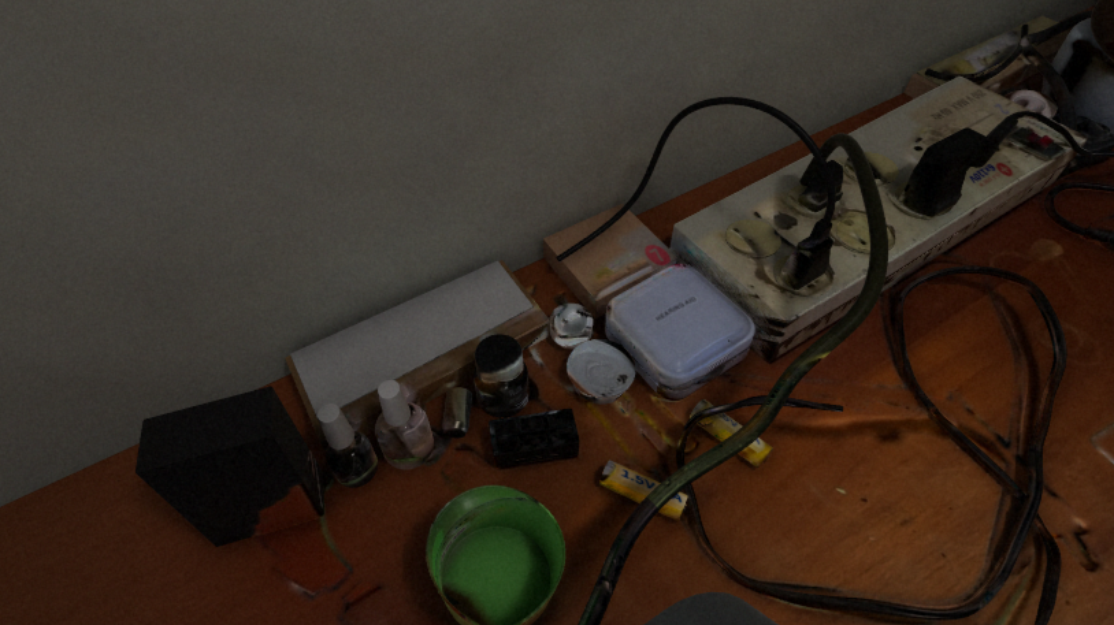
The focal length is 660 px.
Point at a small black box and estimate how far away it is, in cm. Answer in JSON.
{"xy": [554, 426], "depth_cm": 36.5}
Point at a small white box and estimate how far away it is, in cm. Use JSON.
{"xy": [676, 323], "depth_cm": 39.1}
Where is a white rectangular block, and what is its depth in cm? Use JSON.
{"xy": [371, 350], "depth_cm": 40.7}
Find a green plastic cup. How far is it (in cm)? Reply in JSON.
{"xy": [496, 550], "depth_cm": 34.0}
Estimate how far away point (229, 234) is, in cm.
33.5
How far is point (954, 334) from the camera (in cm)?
41.0
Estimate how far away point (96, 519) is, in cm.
36.8
